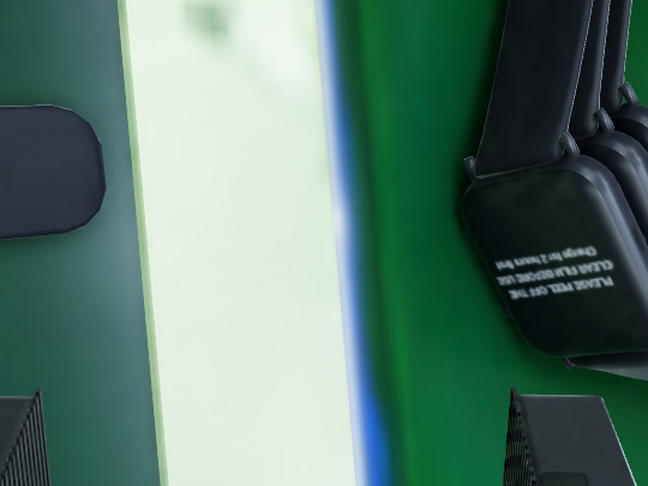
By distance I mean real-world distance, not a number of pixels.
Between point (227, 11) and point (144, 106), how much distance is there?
2.5 cm

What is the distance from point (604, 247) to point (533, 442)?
0.134 metres

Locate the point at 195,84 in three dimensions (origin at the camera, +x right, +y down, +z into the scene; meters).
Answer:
(-0.023, -0.028, 0.232)

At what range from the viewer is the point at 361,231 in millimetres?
256

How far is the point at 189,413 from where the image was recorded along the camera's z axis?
0.742 feet

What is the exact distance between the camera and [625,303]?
247 millimetres

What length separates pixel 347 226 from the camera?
254 millimetres

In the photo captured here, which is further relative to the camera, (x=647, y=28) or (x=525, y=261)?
(x=647, y=28)

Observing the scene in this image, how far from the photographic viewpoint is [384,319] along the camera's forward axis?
257 mm

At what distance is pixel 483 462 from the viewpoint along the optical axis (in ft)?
0.880

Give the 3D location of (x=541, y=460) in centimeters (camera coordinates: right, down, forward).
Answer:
(1.9, 1.9, 11.1)

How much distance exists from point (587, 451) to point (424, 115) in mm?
160

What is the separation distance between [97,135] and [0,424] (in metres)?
0.111

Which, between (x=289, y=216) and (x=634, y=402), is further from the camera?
(x=634, y=402)

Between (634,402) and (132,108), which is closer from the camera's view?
(132,108)

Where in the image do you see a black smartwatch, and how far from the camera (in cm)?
[574,292], 25.4 cm

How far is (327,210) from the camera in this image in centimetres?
24.6

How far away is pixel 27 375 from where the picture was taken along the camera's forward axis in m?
0.213
